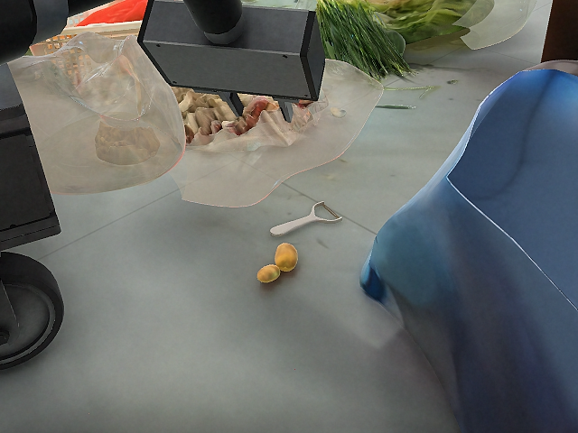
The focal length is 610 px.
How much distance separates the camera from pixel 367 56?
4.739ft

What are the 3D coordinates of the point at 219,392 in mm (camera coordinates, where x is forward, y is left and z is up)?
(720, 83, -208)

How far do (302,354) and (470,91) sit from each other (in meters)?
0.848

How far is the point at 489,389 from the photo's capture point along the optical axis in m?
0.610

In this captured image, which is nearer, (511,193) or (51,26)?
(51,26)

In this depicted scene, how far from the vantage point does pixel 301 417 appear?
692mm

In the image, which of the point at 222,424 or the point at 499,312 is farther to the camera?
the point at 222,424

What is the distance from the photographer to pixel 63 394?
72.1 cm

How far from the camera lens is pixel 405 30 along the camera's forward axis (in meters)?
1.557

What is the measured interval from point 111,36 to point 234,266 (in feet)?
2.206

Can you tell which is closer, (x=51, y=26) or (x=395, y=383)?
(x=51, y=26)

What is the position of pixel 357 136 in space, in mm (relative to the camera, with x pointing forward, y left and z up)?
(1209, -135, 158)

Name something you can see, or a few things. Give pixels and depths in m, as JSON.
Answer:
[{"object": "clear plastic bag", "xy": [255, 179], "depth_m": 1.053}]

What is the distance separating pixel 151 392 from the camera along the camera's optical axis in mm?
722

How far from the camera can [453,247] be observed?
0.617m

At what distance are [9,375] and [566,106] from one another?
81.3cm

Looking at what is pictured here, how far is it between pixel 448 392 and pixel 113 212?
0.605 metres

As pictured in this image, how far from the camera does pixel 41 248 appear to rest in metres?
0.941
